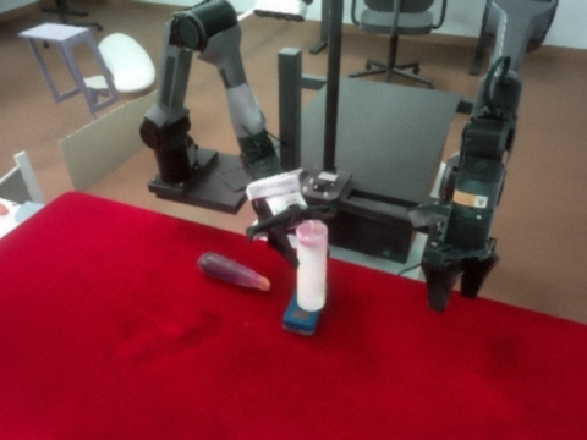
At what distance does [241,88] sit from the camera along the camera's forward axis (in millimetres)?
840

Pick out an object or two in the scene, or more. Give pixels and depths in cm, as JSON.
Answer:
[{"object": "white cylinder", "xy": [318, 232], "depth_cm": 77.7}, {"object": "purple eggplant", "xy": [226, 269], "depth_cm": 92.5}]

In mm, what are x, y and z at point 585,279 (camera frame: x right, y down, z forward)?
(1180, 240, 2028)

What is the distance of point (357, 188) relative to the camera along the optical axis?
3.681 ft

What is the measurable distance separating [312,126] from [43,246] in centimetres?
76.2

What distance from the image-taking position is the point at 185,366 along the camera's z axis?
31.27 inches

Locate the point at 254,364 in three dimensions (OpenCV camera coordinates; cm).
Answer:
(-6.2, 23.4, 79.7)

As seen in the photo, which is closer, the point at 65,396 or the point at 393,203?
the point at 65,396

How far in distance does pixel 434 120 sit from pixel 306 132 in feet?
1.240

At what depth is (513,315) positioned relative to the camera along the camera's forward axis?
0.881 m

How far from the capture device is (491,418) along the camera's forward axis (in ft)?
2.378

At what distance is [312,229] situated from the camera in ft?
2.536

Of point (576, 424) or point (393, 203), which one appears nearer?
point (576, 424)

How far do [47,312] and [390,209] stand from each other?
2.353ft

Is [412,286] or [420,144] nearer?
[412,286]

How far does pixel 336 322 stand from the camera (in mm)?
869

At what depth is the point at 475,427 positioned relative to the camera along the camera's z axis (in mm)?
714

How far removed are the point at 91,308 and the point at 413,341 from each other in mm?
575
